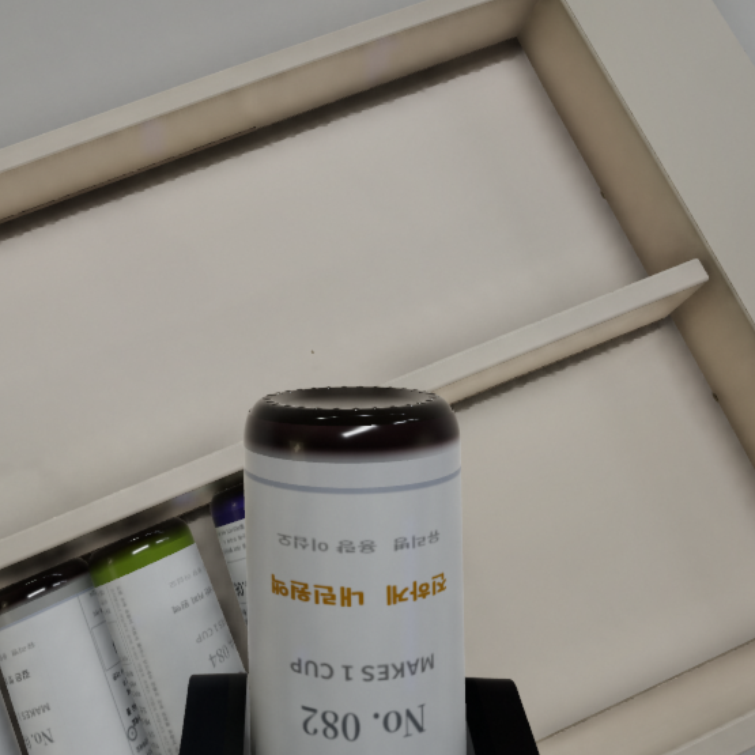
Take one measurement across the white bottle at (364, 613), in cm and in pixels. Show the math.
Real size ≈ 2.2 cm
Edge pixels: (247, 616), (463, 612)
Size in the image = √((463 − 247)² + (616 − 612)²) = 216 px
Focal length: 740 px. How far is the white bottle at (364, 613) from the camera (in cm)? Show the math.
Distance = focal length × real size / size in the image = 740 × 2.2 / 216 = 7.5 cm
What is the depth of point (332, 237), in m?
0.200
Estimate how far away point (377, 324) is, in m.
0.195
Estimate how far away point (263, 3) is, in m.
0.218
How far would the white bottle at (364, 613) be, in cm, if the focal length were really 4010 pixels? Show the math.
Distance = focal length × real size / size in the image = 4010 × 2.2 / 216 = 40.8 cm
